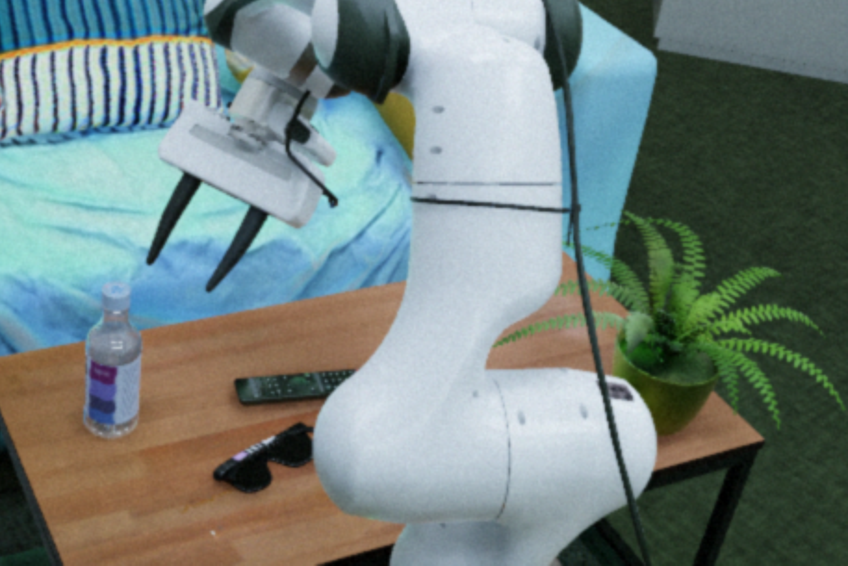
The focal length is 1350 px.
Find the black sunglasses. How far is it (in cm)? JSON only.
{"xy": [236, 472], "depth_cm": 157.5}
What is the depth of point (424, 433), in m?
0.935
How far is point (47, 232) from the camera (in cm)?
203.8
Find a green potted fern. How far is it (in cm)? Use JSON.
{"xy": [659, 342], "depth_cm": 164.0}
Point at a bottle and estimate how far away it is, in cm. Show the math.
Location: (121, 370)
Endpoints: (85, 369), (140, 371)
Size in pixels = √((140 - 85)² + (371 - 369)²) = 55 px
Real size ≈ 6.4 cm
Depth = focal length · real size / size in pixels = 1350 · 6.4 / 55 = 157.1 cm
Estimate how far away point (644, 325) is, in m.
1.607
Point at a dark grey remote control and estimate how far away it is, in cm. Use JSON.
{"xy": [273, 383], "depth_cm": 170.4}
